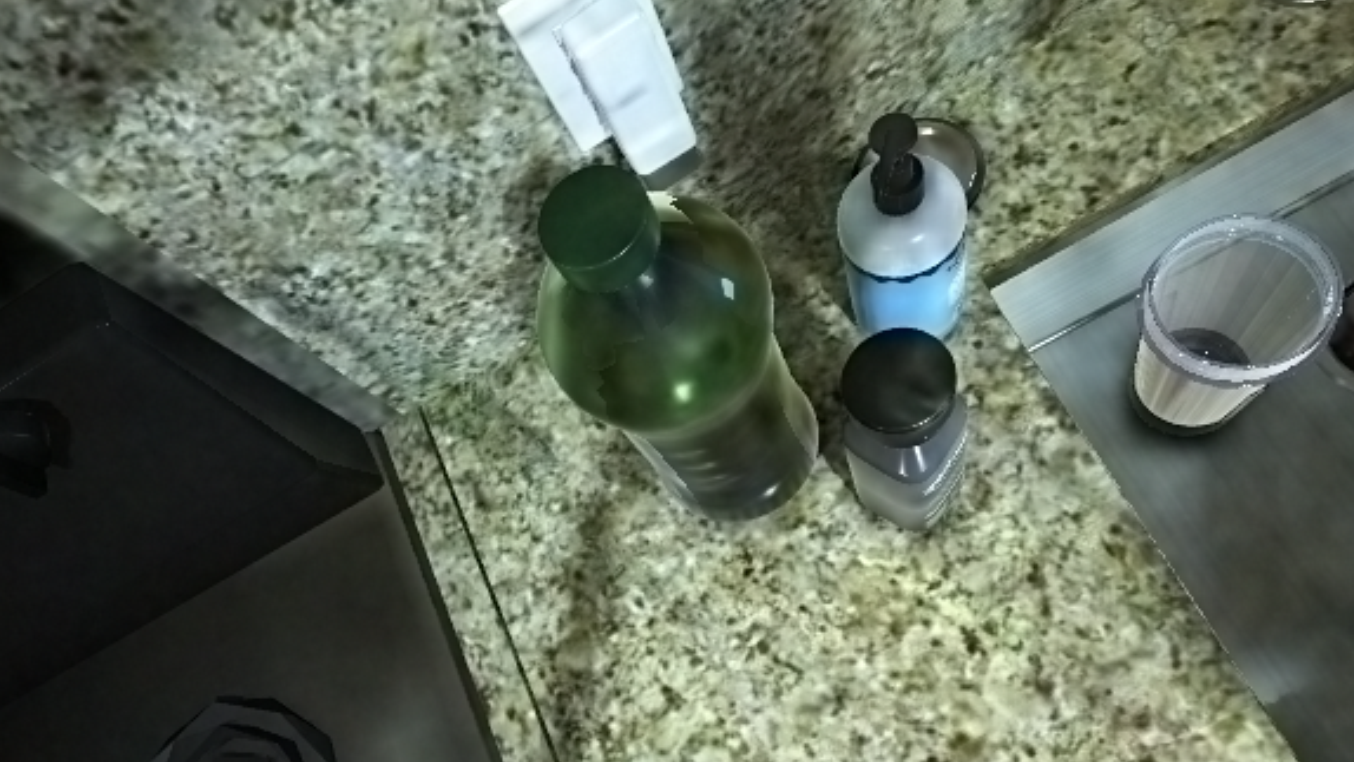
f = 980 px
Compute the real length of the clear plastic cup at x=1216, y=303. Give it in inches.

Approx. 5.7 in

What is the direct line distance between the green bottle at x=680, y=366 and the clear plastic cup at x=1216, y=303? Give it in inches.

Approx. 17.7 in

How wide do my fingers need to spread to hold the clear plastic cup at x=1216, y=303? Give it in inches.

Approx. 3.9 in

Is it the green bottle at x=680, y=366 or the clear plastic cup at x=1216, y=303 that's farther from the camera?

The clear plastic cup

